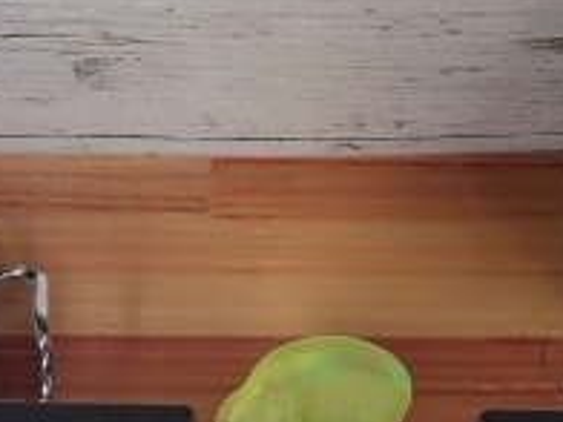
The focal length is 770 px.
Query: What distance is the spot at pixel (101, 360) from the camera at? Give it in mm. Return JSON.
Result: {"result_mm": 197}
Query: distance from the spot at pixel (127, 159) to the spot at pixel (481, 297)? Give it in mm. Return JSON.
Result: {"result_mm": 100}
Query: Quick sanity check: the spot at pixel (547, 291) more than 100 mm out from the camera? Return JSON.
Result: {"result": true}
